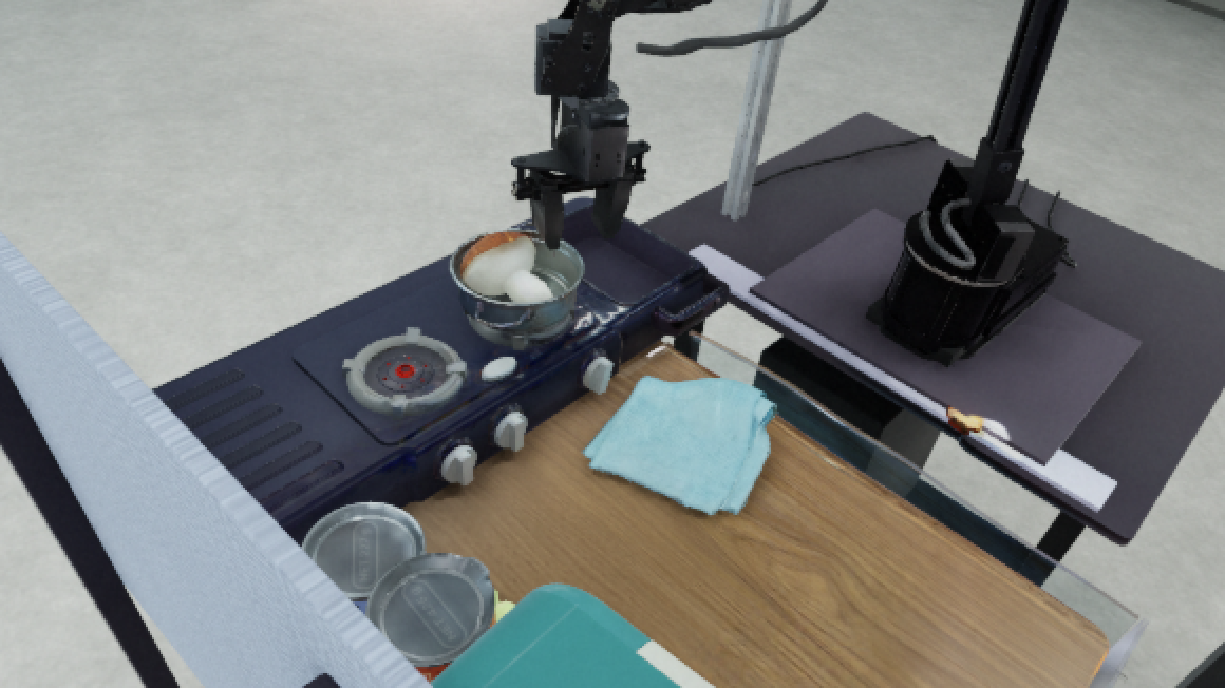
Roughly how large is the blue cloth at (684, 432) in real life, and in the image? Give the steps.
True size ≈ 12.0 cm
Edge pixels: (621, 406), (762, 464)
Apparent size = √((762 − 621)² + (464 − 406)²) = 152 px
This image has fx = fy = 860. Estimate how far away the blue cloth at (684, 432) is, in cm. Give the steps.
Depth = focal length × true size ÷ apparent size = 860 × 12.0 ÷ 152 = 67.9 cm
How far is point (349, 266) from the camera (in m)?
1.884
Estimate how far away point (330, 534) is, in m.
0.505
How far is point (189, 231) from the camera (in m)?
1.912
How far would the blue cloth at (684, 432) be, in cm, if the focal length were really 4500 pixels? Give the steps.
Depth = focal length × true size ÷ apparent size = 4500 × 12.0 ÷ 152 = 355.3 cm
